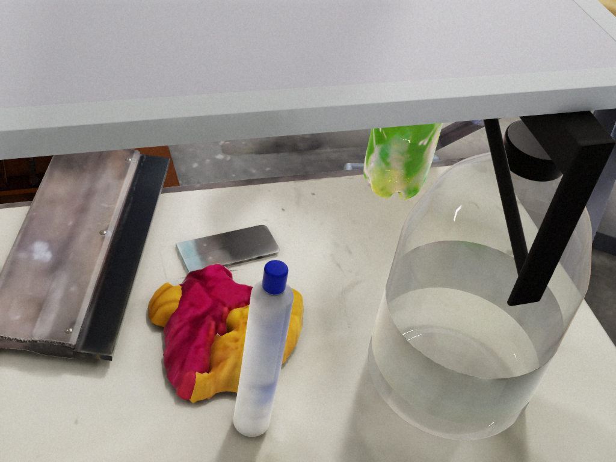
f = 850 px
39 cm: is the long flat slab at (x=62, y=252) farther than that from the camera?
yes
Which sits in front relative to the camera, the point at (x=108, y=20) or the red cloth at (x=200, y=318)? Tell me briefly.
The point at (x=108, y=20), by the look of it.
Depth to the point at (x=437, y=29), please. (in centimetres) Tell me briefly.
I'd estimate 40.7 cm.
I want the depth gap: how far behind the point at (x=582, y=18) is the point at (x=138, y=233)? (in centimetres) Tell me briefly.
About 44.3 cm.
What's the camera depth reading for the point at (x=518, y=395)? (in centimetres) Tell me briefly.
Looks like 71.3 cm.
